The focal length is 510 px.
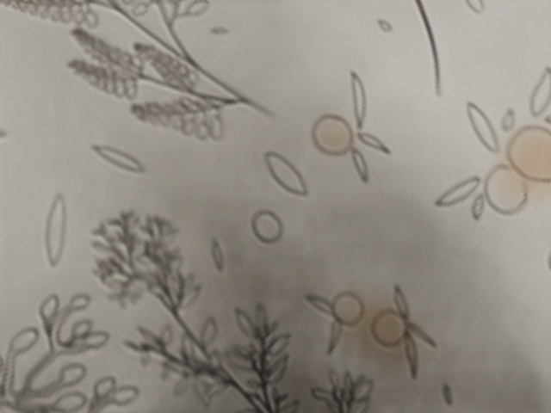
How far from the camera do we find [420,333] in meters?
0.100

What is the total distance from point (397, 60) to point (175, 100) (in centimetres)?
4.6

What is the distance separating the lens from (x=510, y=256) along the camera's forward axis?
10.1cm

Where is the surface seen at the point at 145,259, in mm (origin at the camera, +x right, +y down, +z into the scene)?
(-26, 10, 100)

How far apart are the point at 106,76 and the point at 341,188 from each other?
5.3 centimetres

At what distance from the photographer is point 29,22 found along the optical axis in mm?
104

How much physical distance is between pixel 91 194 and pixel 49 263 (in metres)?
0.016

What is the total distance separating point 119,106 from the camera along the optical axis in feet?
0.337

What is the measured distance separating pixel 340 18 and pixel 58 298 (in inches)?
3.17

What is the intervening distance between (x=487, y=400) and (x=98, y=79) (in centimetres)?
10.1

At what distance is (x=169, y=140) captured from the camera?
102 millimetres

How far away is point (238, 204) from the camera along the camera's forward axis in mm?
101

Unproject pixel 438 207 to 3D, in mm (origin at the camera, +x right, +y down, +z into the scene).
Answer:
(33, 0, 102)

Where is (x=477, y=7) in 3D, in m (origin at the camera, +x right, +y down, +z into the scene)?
(0.042, -0.042, 0.106)

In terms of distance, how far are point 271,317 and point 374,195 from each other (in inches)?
1.25

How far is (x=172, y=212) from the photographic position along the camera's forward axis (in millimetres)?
101

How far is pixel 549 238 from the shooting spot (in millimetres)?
102

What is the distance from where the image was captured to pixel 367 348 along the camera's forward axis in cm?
9.9
